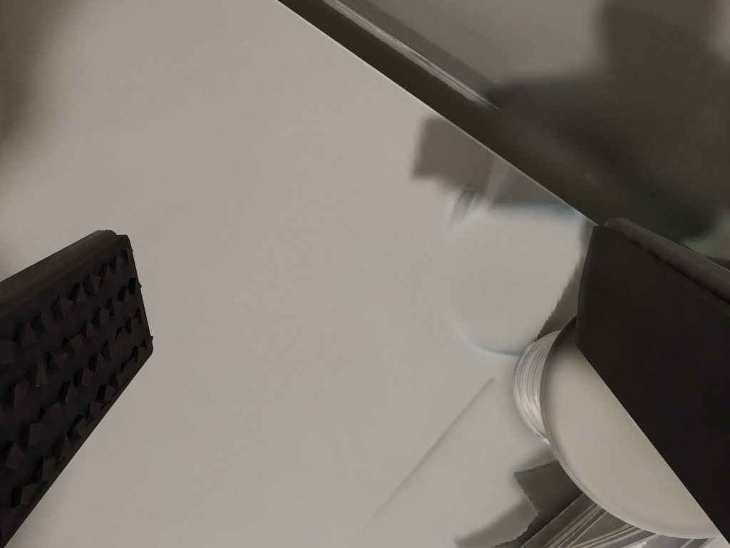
Prompt: Is the point at (401, 508) in excess of 40 centimeters from the lens?
Response: No.

Prompt: Is the point at (129, 484) in excess of 50 centimeters from the lens?
Response: No.

Prompt: Is the point at (247, 26) in excess of 10 centimeters from the lens?
Response: Yes.

Prompt: Is the point at (537, 449) in excess of 15 centimeters from the lens?
Response: Yes.

Prompt: Is the point at (160, 16) in excess of 60 centimeters from the lens?
Response: No.

Prompt: Is the point at (569, 397) in excess of 30 centimeters from the lens?
Response: No.

Prompt: For the log: distance between the point at (537, 449) and the point at (247, 26)?
Response: A string stretched from the point at (537, 449) to the point at (247, 26) would measure 27.3 centimeters.

Prompt: Estimate depth: the point at (348, 415).
Response: In this image, the depth of the point at (348, 415) is roughly 22.5 centimeters.

